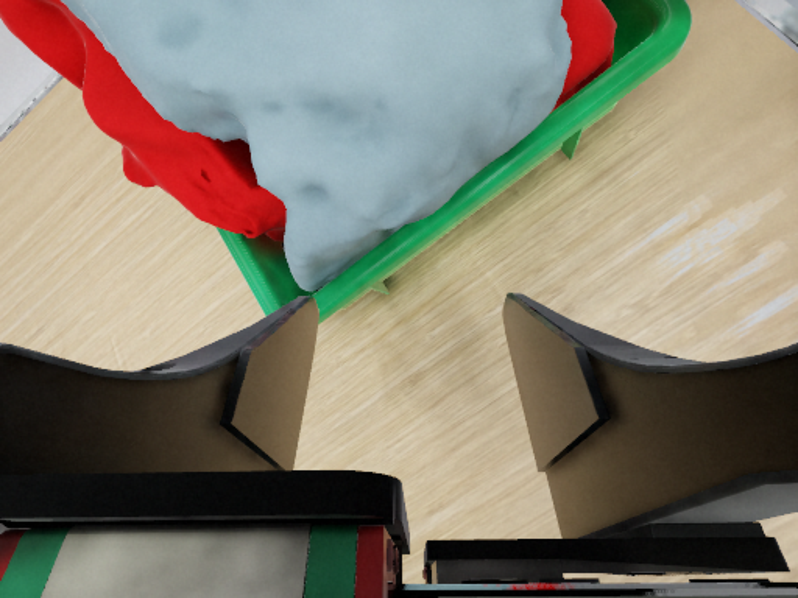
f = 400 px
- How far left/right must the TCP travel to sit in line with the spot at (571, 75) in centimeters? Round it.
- Right 7 centimeters
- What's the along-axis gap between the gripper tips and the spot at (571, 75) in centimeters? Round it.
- About 9 centimeters
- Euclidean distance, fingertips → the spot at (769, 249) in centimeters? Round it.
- About 20 centimeters
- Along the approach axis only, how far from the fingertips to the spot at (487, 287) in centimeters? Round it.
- About 6 centimeters
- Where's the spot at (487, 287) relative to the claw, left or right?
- Right
